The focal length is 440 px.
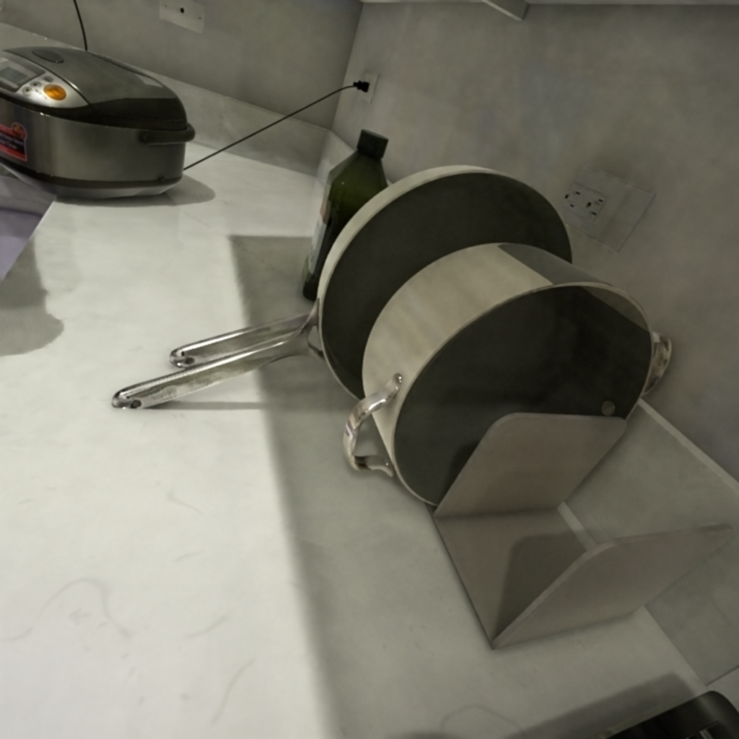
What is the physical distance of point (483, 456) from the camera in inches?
15.83

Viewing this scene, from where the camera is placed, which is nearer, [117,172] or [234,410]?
[234,410]

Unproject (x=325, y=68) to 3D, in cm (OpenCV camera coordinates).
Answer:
(-14.0, -95.1, 138.9)

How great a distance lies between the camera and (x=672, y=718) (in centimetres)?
31.3

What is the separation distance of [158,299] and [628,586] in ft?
2.074

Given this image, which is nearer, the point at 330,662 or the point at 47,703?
the point at 47,703

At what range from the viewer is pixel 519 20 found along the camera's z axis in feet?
2.308

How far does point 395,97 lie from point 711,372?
3.210 ft

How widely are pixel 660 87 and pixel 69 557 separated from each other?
0.725 meters

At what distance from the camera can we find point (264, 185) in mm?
1260

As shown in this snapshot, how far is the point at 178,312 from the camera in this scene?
0.605 meters

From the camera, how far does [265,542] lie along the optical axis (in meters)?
0.372

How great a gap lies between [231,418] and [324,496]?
0.135 meters

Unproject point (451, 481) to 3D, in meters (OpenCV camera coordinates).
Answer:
(0.093, 0.127, 0.496)

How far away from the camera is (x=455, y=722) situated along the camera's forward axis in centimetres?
30.8

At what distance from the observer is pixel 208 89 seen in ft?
4.355

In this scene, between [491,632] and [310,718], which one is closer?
[310,718]

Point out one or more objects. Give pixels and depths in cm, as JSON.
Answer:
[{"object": "grey pan rack", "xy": [511, 493], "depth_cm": 46.3}, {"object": "pot", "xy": [597, 347], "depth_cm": 48.3}]
